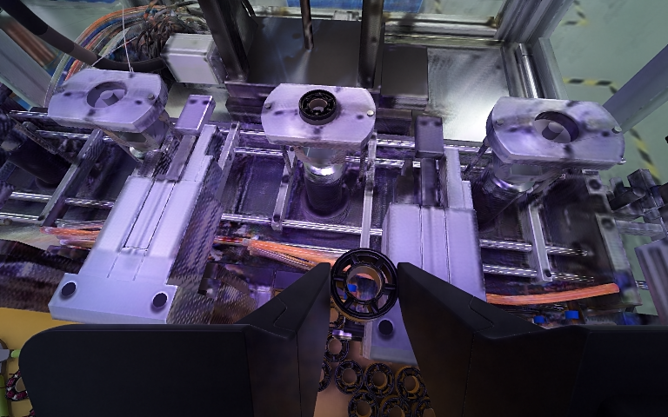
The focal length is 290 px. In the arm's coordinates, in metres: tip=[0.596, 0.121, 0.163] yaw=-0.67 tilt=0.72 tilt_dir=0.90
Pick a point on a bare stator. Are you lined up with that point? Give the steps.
Bare stator: pixel (420, 397)
Spot straight below the gripper: (350, 309)
Gap right in the picture ≈ 0.059 m
Gap up in the picture ≈ -0.062 m
Picture right, in the arm's axes = (cos(yaw), sin(yaw)) = (cos(-0.67), sin(-0.67)) = (0.784, -0.621)
Picture up, in the arm's axes = (-sin(yaw), cos(yaw)) = (0.621, 0.784)
Move = gap right · picture right + gap up · picture up = 0.059 · (0.784, -0.621) + (-0.062) · (0.621, 0.784) = (0.008, -0.085) m
New position = tip + move = (0.596, 0.121) + (0.008, -0.085) = (0.604, 0.036) m
Length of the move = √(0.008² + (-0.085)²) = 0.085 m
Lined up (within 0.02 m)? 0.085 ≥ 0.02, so no
